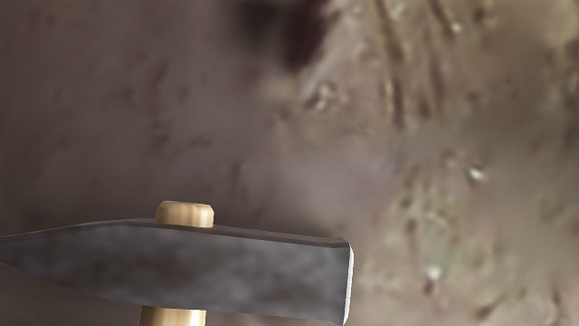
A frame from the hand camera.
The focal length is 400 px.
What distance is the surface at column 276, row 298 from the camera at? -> It's roughly 6.3 inches from the lens.
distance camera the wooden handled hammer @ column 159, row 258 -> Maybe 6.2 inches.
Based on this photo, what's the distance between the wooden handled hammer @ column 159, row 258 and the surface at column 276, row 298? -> My estimate is 1.9 inches.
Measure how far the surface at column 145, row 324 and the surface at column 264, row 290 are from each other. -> Straight line: 2.1 inches.
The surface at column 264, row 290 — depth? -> About 6.3 inches from the camera.
